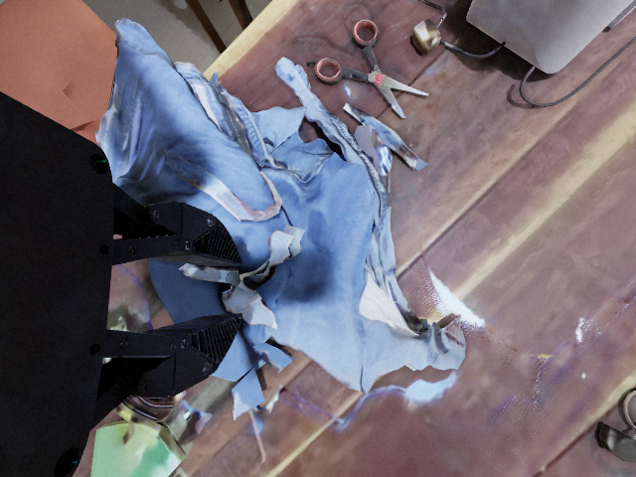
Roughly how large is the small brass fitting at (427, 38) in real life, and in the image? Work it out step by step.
Real size ≈ 3.2 cm
Edge pixels: (417, 24), (435, 48)
Apparent size = √((435 - 417)² + (48 - 24)²) = 30 px
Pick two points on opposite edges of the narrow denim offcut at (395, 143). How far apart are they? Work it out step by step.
Real size ≈ 11.0 cm
Edge pixels: (352, 105), (423, 167)
Apparent size = √((423 - 352)² + (167 - 105)²) = 94 px
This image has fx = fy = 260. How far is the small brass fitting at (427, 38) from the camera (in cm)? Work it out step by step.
Distance = focal length · real size / apparent size = 260 · 3.2 / 30 = 27.7 cm
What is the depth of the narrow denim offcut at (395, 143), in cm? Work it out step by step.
Distance = focal length · real size / apparent size = 260 · 11.0 / 94 = 30.4 cm
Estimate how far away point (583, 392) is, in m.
0.25
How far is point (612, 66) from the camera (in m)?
0.28
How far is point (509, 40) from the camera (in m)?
0.26
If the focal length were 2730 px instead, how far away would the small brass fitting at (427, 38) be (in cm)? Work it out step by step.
Distance = focal length · real size / apparent size = 2730 · 3.2 / 30 = 291.2 cm
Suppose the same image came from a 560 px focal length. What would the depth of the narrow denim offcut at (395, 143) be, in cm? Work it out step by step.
Distance = focal length · real size / apparent size = 560 · 11.0 / 94 = 65.5 cm
